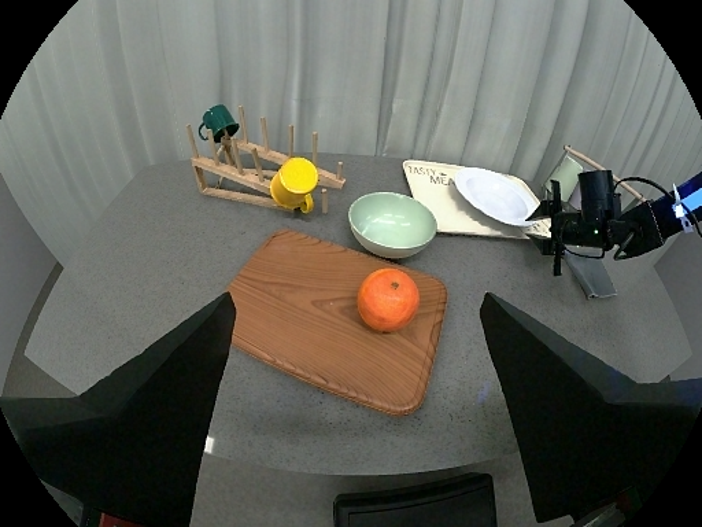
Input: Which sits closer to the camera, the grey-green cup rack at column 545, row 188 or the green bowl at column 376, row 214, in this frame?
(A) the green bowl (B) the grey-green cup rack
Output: A
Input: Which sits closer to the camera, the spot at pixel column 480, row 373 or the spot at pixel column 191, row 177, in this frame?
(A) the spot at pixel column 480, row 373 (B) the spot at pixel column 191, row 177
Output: A
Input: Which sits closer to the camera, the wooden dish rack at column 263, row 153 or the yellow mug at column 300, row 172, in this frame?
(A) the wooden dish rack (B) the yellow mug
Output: B
